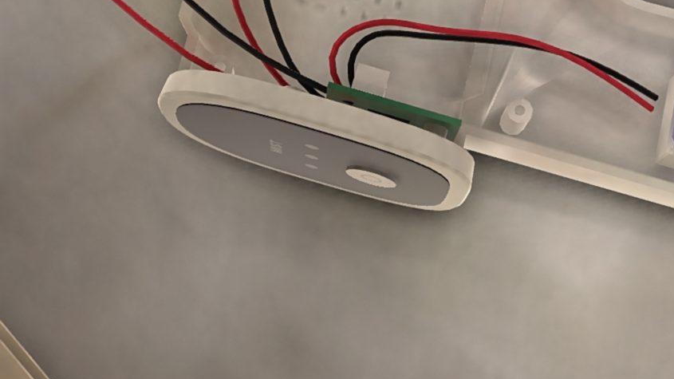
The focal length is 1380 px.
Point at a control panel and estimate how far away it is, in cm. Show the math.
Pixel: (363, 151)
Edge pixels: (170, 74), (474, 161)
Span in the image = sqrt((474 - 170)^2 + (161 - 74)^2) = 316 px
Real span: about 5.7 cm
Depth = focal length * real span / span in the image = 1380 * 5.7 / 316 = 24.9 cm
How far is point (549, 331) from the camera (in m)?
0.278
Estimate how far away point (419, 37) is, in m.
0.271
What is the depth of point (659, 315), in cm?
28.0
